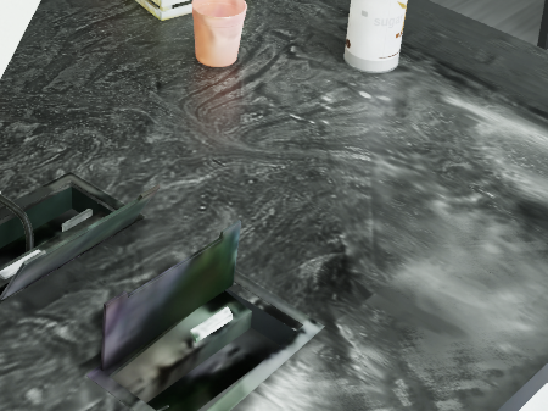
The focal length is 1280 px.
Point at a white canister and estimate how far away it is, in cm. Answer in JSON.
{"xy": [370, 31], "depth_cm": 175.8}
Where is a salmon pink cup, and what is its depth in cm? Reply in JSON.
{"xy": [213, 15], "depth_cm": 180.0}
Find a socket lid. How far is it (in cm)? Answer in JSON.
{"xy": [118, 337], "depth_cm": 127.5}
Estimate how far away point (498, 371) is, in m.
1.319
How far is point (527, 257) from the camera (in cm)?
147.6
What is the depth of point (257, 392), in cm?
127.5
